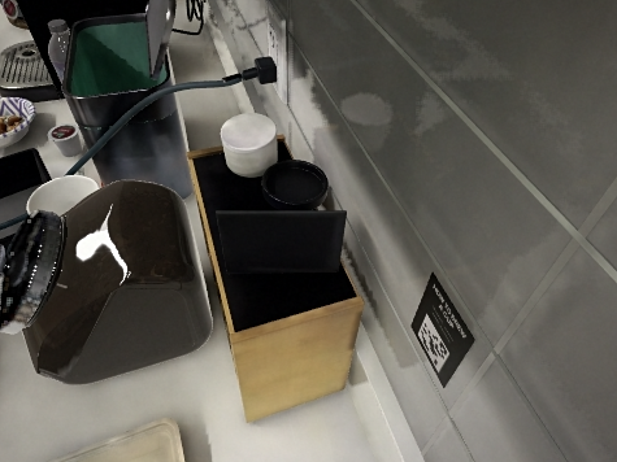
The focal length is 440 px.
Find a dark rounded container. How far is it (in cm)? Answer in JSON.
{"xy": [148, 284], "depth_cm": 43.2}
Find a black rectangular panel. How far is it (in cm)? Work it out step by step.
Position in the image: (257, 251)
Edges: (220, 242), (342, 242)
Size in the image = 342 − 220 = 122 px
True size ≈ 10.4 cm
Depth = focal length × true size / size in the image = 440 × 10.4 / 122 = 37.5 cm
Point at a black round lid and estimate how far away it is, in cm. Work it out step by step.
Position in the image: (309, 182)
Edges: (262, 184), (328, 184)
Size in the image = 328 − 262 = 66 px
True size ≈ 7.1 cm
Depth = focal length × true size / size in the image = 440 × 7.1 / 66 = 47.3 cm
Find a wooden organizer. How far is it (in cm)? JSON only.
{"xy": [296, 364], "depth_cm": 43.7}
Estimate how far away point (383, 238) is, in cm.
37.0
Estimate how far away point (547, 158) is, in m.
0.18
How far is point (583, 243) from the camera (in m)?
0.17
